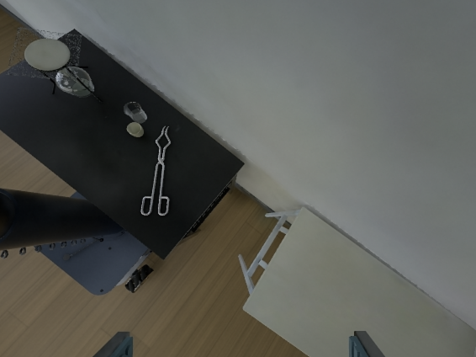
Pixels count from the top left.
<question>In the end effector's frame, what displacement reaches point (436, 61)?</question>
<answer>16.7 cm to the right, 17.9 cm up, 8.2 cm forward</answer>
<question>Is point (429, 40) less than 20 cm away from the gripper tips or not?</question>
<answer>no</answer>
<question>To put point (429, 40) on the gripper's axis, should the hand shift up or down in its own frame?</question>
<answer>up</answer>
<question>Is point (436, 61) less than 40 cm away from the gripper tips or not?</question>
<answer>yes</answer>
